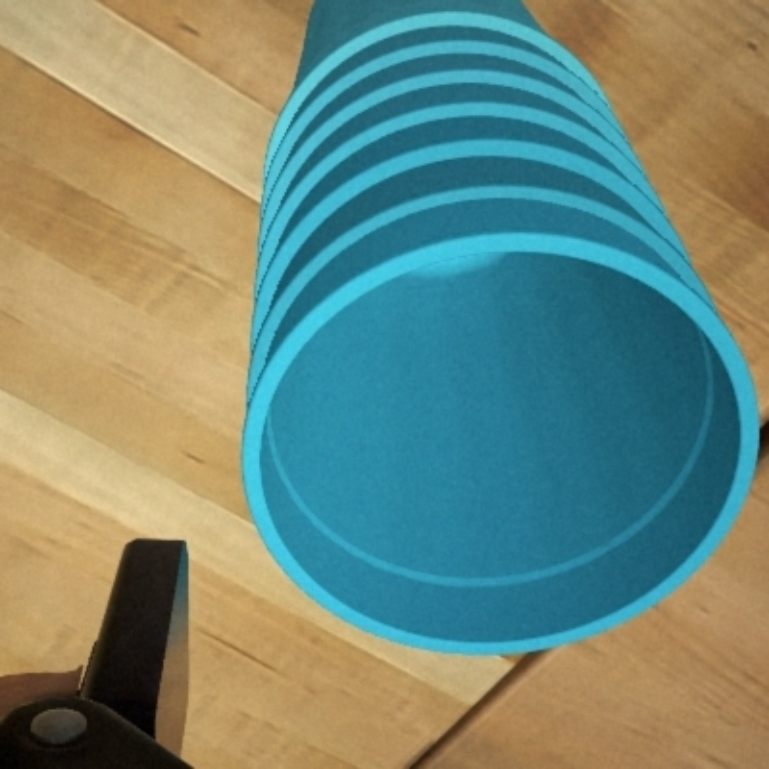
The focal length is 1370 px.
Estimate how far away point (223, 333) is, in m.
0.444
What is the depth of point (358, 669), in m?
0.519
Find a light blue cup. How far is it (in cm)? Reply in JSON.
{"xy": [433, 418], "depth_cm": 26.8}
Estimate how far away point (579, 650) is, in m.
0.511
